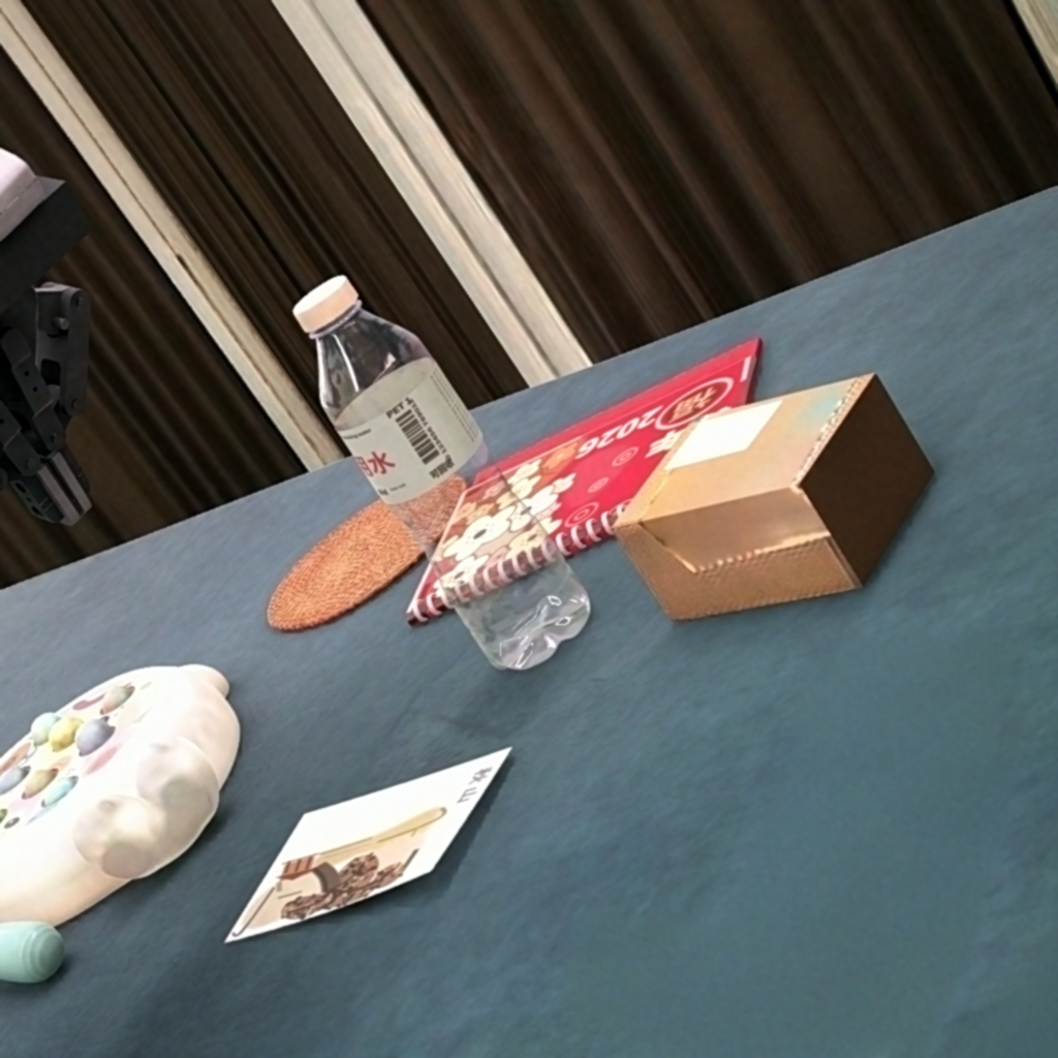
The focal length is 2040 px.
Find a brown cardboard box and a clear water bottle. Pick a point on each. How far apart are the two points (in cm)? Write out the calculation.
Brown cardboard box: at (765, 472), depth ≈ 92.2 cm
Clear water bottle: at (542, 608), depth ≈ 102.7 cm
Difference across the image ≈ 11.9 cm
Depth difference = 102.7 - 92.2 = 10.5 cm
Total distance = sqrt(difference across the image^2 + depth difference^2) = sqrt(11.9^2 + 10.5^2) = 15.9 cm
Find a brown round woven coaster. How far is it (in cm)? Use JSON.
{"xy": [367, 553], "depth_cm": 132.5}
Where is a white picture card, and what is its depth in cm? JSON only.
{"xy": [363, 839], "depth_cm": 98.2}
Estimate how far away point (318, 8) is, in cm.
162.1
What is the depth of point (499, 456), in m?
1.35
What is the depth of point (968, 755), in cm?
75.5
